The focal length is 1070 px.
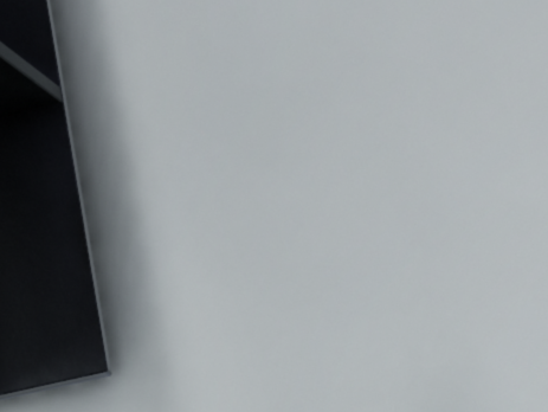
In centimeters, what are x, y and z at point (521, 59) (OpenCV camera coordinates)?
(7.0, -4.1, 30.0)

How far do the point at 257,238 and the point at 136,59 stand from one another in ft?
0.21

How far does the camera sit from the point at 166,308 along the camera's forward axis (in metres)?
0.28

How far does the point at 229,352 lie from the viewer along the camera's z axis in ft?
0.91

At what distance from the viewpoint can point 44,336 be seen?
0.27 metres

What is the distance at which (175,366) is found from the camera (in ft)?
0.90

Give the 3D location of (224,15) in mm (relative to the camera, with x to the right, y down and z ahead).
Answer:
(-14, -54, 310)

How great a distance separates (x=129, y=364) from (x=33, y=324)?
0.086 ft

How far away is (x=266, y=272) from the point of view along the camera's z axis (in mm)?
283

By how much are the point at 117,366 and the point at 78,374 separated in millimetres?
11

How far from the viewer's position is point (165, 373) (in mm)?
275

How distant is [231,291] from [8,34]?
3.81 inches

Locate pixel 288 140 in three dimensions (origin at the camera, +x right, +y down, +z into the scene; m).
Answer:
(0.004, -0.018, 0.295)

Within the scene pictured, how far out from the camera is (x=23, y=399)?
27.4cm

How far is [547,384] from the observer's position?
0.27 m

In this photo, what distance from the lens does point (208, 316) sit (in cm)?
27.9
